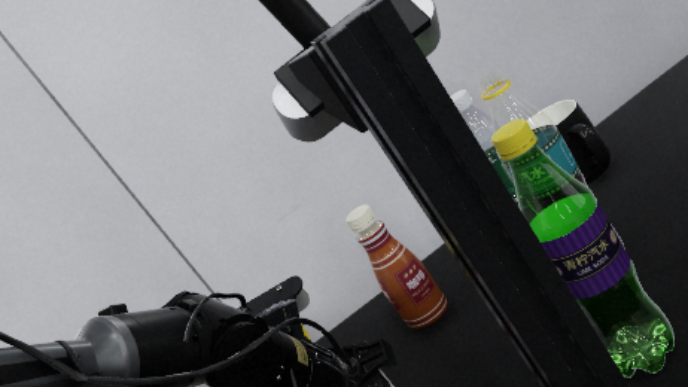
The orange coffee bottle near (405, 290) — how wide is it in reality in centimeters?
I'd say 5.2 centimetres.
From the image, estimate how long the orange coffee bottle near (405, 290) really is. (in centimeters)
16.7 centimetres.
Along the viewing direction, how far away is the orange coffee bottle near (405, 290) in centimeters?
Depth: 93.9 centimetres.
